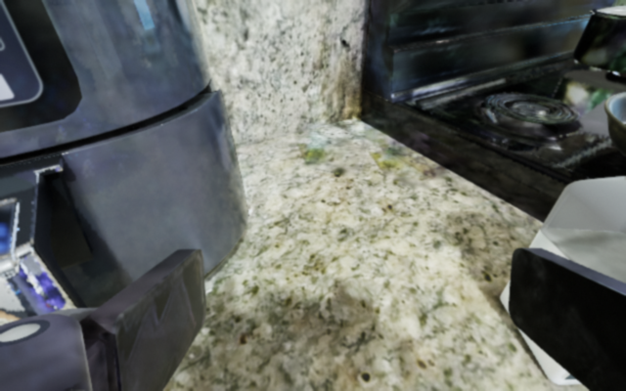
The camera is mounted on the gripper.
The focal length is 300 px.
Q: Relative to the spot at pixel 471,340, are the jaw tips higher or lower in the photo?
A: The jaw tips are higher in the photo.
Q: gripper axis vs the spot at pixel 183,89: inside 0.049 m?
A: no
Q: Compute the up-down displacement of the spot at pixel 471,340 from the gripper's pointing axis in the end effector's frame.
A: 0.112 m down in the tool frame.
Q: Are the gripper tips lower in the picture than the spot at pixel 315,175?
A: Yes.
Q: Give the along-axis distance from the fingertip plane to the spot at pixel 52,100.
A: 0.050 m from the fingertips.
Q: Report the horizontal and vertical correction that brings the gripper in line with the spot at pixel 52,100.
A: 0.134 m to the left and 0.061 m up, then it's aligned.
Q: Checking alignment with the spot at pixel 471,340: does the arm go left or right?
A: My answer: right.
